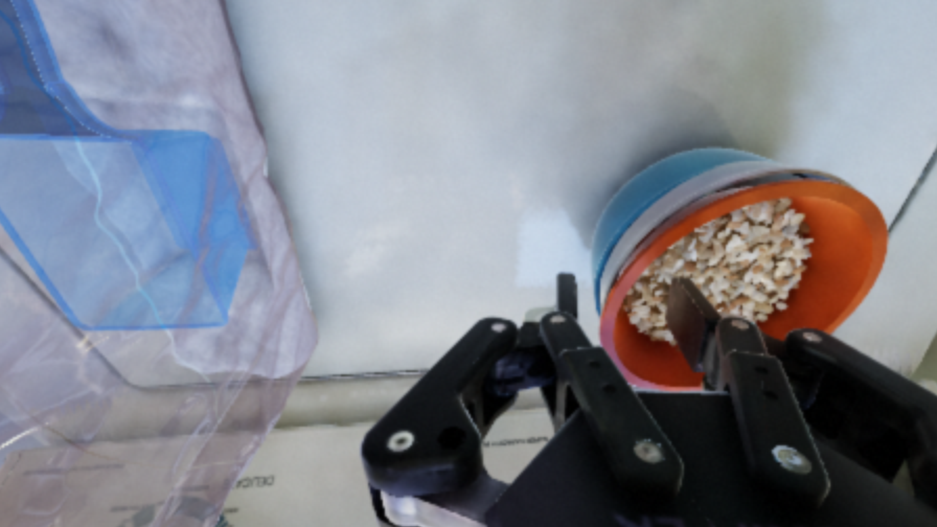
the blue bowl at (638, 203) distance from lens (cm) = 17.1
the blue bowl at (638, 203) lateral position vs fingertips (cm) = right: 0.7
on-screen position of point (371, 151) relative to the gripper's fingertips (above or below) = above
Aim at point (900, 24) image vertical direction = up
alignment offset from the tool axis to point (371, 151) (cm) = left: 11.4 and up: 5.4
